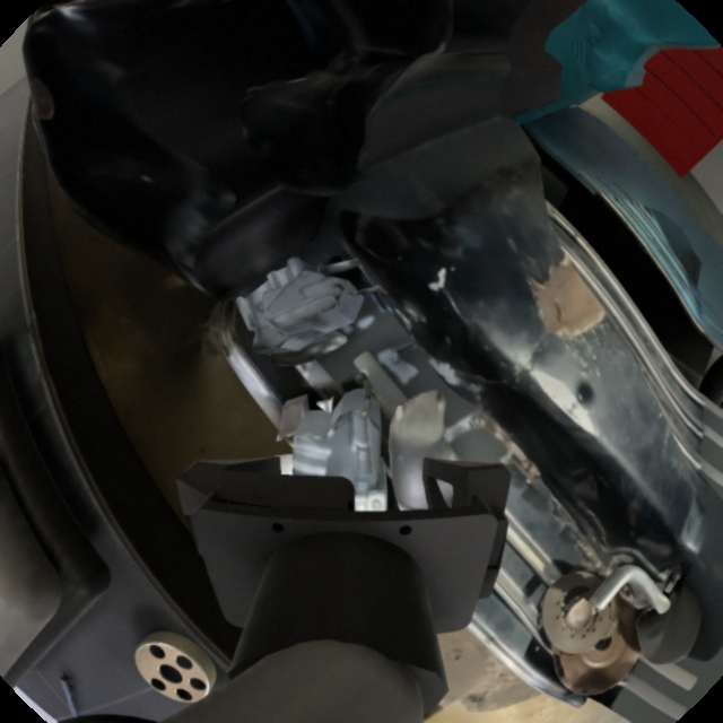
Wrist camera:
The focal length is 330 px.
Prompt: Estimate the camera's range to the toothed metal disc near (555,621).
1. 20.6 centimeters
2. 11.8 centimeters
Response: 1

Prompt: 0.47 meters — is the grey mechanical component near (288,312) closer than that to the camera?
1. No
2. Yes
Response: 2

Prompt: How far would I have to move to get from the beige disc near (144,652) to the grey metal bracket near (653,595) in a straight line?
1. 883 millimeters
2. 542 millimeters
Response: 2

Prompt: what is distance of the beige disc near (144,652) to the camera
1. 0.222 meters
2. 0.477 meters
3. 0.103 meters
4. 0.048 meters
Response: 1

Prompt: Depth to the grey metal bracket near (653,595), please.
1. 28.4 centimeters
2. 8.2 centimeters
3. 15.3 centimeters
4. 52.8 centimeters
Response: 3

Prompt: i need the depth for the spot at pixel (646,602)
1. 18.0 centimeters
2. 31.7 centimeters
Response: 1

